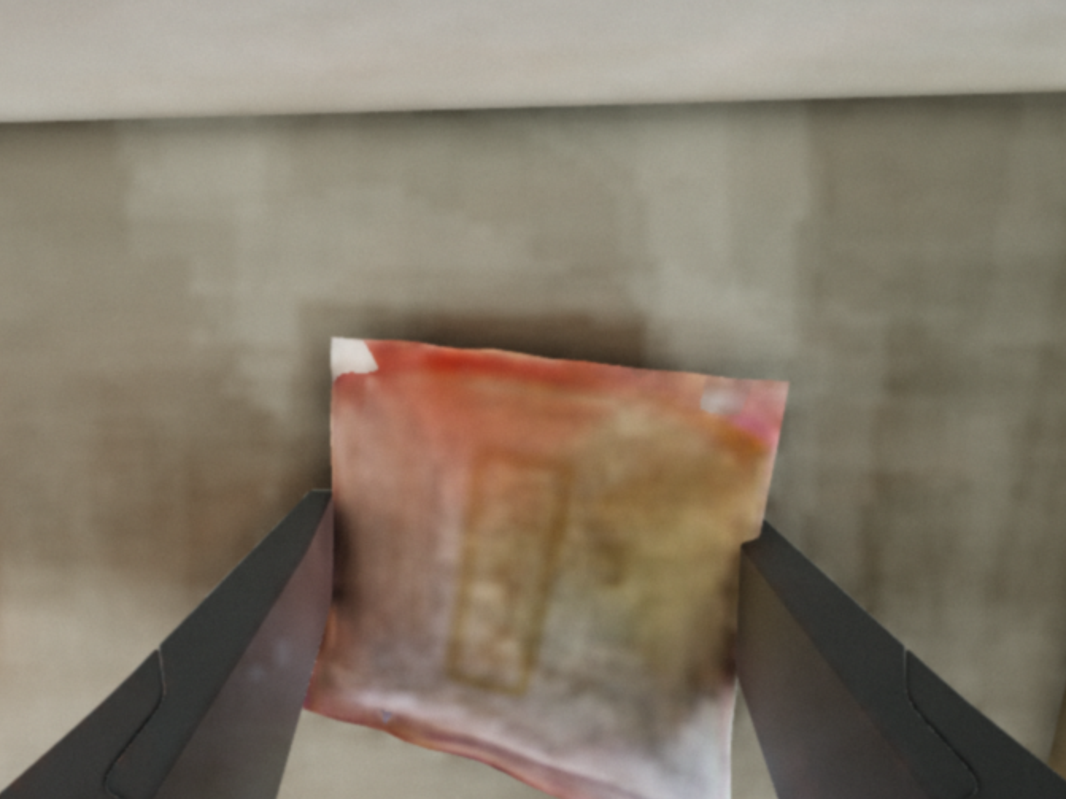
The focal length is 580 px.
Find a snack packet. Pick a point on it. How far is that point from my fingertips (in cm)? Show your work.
Where the fingertips would meet: at (518, 510), depth ≈ 10.4 cm
Snack packet: at (455, 478), depth ≈ 8.8 cm
Ahead = object depth − fingertip depth = 8.8 − 10.4 = -1.6 cm
Right of the fingertips ≈ -1.0 cm
Down from the fingertips ≈ -0.9 cm
Distance = √(ahead² + right² + down²) = √((-1.6)² + (-1.0)² + (-0.9)²) = 2.1 cm
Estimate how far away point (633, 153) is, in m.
0.099
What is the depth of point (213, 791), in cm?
6.6
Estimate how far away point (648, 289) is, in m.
0.104
